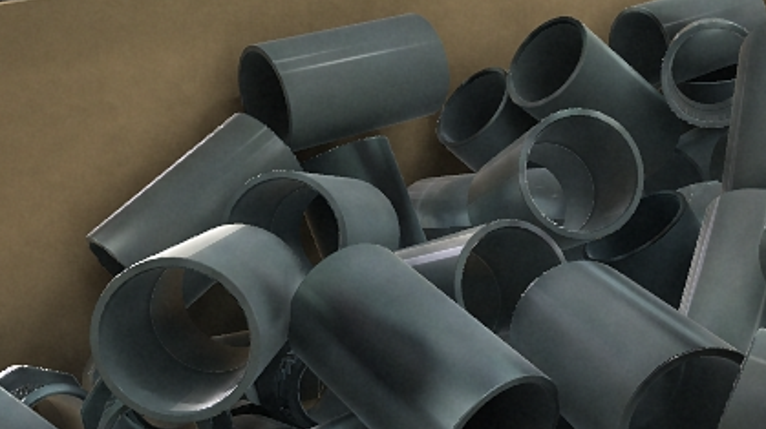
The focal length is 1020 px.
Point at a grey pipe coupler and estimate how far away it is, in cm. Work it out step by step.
Location: (337, 103)
Edges: (243, 103), (447, 63)
Size in pixels = √((447 - 243)² + (103 - 63)²) = 208 px
Physical size ≈ 5.5 cm
Distance = focal length · physical size / size in pixels = 1020 · 5.5 / 208 = 27.0 cm
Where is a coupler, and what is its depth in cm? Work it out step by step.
Location: (448, 428)
Edges: (365, 425), (473, 317)
Size in pixels = √((473 - 365)² + (425 - 317)²) = 153 px
Physical size ≈ 2.7 cm
Distance = focal length · physical size / size in pixels = 1020 · 2.7 / 153 = 18.0 cm
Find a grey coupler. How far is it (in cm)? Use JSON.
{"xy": [604, 192], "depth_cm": 23.6}
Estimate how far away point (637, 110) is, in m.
0.288
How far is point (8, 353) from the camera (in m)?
0.248
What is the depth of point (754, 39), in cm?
23.8
